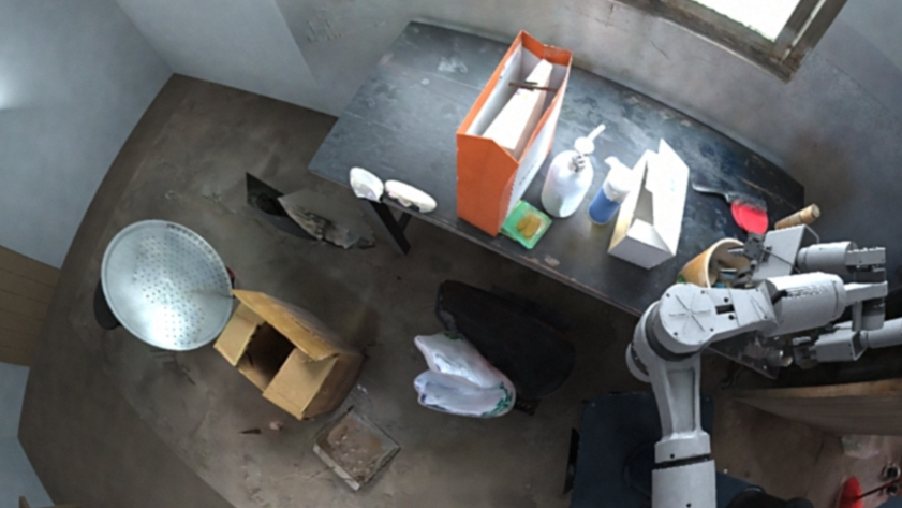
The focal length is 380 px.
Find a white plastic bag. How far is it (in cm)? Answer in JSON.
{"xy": [484, 393], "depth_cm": 98.2}
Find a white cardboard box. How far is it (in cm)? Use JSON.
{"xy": [648, 246], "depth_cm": 62.1}
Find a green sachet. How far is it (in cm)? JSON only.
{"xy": [522, 227], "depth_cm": 75.3}
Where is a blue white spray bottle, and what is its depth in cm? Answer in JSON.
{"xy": [617, 194], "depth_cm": 61.6}
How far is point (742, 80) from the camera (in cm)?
66.3
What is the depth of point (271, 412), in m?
1.44
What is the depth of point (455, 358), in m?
0.99
